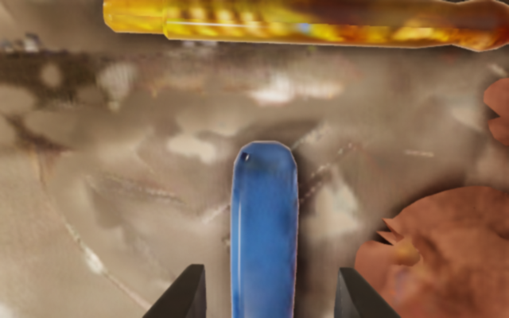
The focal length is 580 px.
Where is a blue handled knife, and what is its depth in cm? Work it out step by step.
Pixel: (272, 231)
Endpoints: (230, 229), (297, 229)
Size in pixels = 297 - 230 = 67 px
Real size ≈ 1.5 cm
Distance = focal length × real size / size in pixels = 580 × 1.5 / 67 = 13.0 cm
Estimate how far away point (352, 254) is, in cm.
14.8
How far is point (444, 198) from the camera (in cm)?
13.6
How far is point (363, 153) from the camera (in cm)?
13.9
